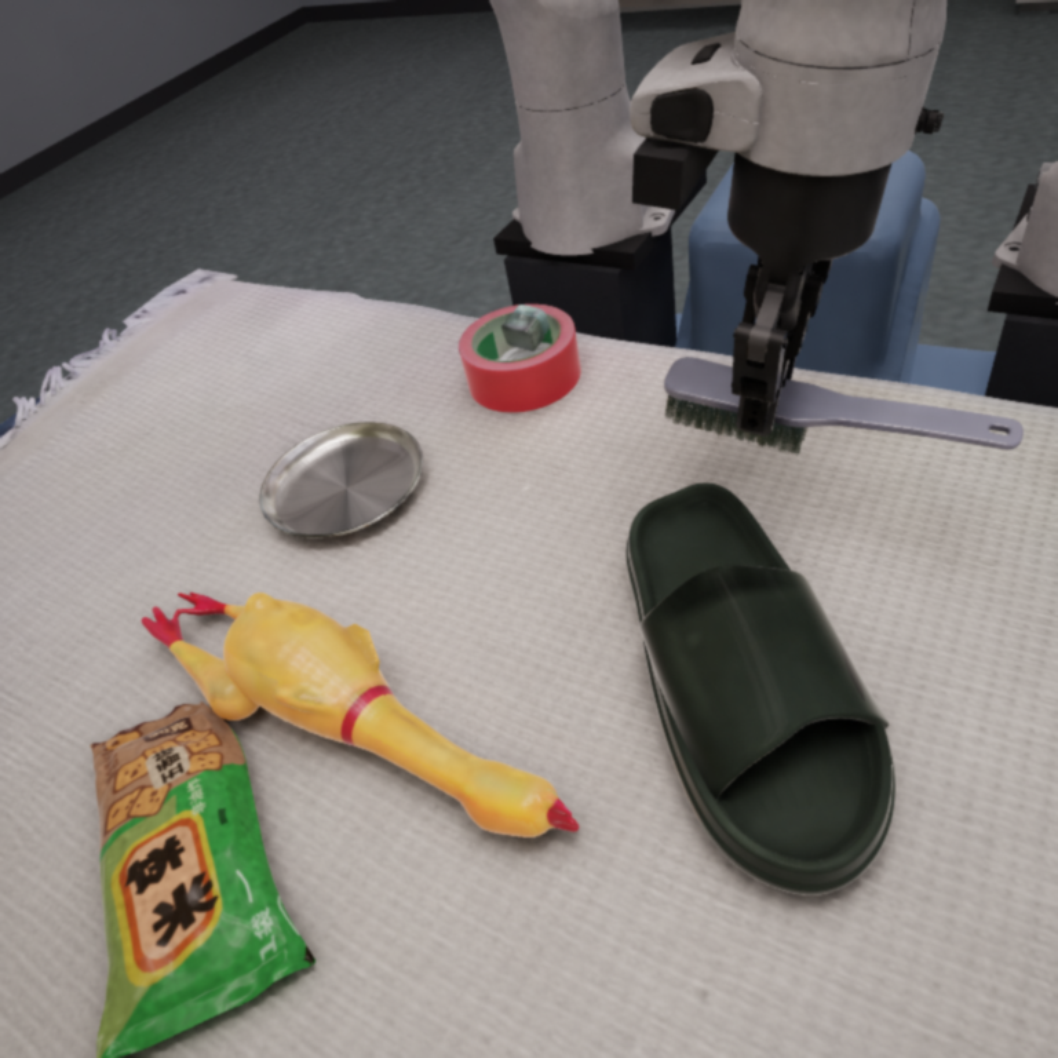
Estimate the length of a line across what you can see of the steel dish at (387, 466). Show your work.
True size ≈ 13.7 cm
Edges: (261, 511), (421, 448)
Size in the image = √((421 - 261)² + (511 - 448)²) = 172 px
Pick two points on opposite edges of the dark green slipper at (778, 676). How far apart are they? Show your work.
True size ≈ 11.0 cm
Edges: (665, 740), (841, 641)
Size in the image = √((841 - 665)² + (740 - 641)²) = 202 px
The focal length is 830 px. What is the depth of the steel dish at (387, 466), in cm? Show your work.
Distance from the camera = focal length × true size / size in the image = 830 × 13.7 / 172 = 66.1 cm
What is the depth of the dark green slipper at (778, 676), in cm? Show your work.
Distance from the camera = focal length × true size / size in the image = 830 × 11.0 / 202 = 45.2 cm
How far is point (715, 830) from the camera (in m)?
0.420
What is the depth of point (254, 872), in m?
0.441
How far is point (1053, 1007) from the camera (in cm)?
36.2
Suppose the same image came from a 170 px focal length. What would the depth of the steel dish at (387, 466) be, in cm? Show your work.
Distance from the camera = focal length × true size / size in the image = 170 × 13.7 / 172 = 13.5 cm
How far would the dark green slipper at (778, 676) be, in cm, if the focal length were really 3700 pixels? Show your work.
Distance from the camera = focal length × true size / size in the image = 3700 × 11.0 / 202 = 201.5 cm
